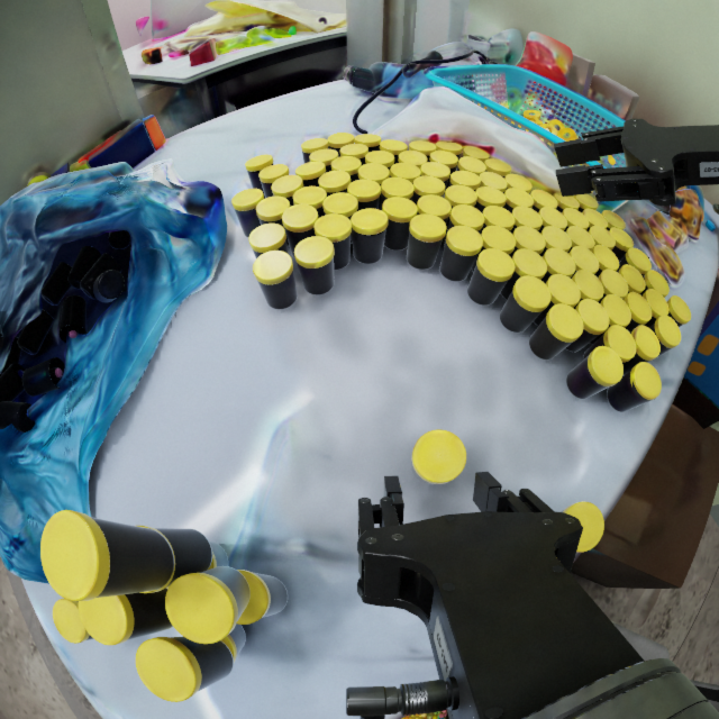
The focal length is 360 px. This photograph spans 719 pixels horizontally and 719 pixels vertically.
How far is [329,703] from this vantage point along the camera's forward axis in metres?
0.162

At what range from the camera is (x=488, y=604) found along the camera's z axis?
0.078 meters

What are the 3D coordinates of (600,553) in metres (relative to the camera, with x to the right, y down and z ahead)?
(0.493, 0.396, 0.551)

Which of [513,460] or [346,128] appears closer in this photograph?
[513,460]

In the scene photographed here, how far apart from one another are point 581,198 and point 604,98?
0.410m

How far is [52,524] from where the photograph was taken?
8.5 centimetres

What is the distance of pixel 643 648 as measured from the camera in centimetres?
44.2

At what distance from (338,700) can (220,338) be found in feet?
0.976

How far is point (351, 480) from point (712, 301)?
101.9cm

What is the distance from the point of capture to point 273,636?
0.186 meters

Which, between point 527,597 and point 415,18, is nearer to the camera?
point 527,597

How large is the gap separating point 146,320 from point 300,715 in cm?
33.8

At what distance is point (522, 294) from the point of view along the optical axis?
25.9 centimetres

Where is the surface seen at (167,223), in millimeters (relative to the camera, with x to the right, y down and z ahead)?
(-177, -126, 286)

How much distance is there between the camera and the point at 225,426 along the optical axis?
0.260 m

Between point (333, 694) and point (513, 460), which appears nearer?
point (333, 694)

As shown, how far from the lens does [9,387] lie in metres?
0.243
